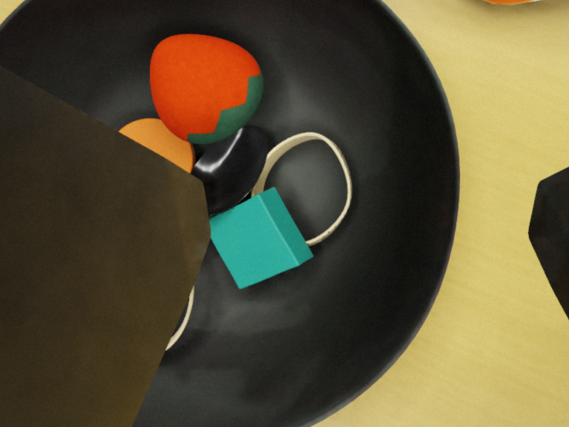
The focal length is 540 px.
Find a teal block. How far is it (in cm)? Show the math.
Pixel: (259, 224)
Edge pixels: (221, 258), (293, 221)
Apparent size = √((293 − 221)² + (258 − 221)²) = 81 px
Physical size ≈ 3.3 cm
Depth = focal length × physical size ÷ apparent size = 540 × 3.3 ÷ 81 = 22.0 cm
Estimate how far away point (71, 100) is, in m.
0.22
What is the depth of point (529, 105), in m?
0.25
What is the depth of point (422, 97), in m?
0.20
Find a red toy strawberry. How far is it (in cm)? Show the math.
Pixel: (207, 89)
Edge pixels: (150, 89), (263, 89)
Apparent size = 263 − 150 = 113 px
Physical size ≈ 4.2 cm
Depth = focal length × physical size ÷ apparent size = 540 × 4.2 ÷ 113 = 20.1 cm
